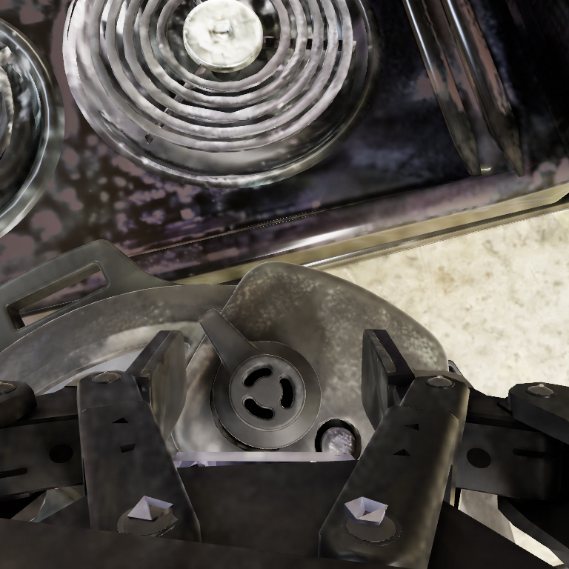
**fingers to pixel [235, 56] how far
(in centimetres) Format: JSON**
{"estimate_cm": 30.8}

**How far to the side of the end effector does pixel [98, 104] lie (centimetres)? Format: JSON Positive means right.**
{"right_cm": -13.2}

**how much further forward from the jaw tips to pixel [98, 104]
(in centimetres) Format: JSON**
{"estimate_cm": 27.9}

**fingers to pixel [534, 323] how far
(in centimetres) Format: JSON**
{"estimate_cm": 33.6}

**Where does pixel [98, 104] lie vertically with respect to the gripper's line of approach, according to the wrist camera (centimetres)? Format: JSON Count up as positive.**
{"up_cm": 9.8}

